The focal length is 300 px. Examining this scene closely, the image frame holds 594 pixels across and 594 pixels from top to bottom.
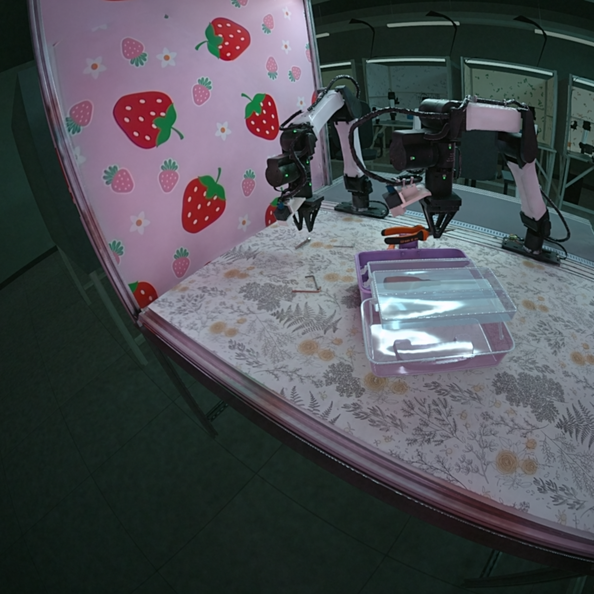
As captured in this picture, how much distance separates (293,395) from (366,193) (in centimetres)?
75.4

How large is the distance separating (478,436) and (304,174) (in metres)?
0.622

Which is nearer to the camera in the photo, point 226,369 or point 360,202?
point 226,369

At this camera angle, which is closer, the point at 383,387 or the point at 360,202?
the point at 383,387

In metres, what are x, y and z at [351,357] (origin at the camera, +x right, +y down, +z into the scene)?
(0.098, 0.110, 0.537)

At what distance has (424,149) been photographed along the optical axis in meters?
0.447

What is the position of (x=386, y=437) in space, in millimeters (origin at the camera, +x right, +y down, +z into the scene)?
(133, 208, 402)

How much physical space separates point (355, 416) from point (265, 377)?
17.5 cm

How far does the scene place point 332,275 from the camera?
753mm

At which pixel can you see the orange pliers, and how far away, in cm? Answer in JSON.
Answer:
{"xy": [419, 231], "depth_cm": 57.4}

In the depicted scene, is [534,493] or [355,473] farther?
[355,473]

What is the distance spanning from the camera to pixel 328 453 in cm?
46.2

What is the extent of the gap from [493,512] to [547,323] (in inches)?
16.92

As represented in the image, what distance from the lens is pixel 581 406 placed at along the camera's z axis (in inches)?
13.44

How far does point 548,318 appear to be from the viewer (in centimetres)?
51.9

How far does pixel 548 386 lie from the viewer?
1.300 ft

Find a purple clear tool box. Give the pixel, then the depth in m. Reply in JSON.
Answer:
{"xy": [458, 318], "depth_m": 0.406}

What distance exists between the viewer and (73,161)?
1.691 ft

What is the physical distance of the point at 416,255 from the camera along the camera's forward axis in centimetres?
67.8
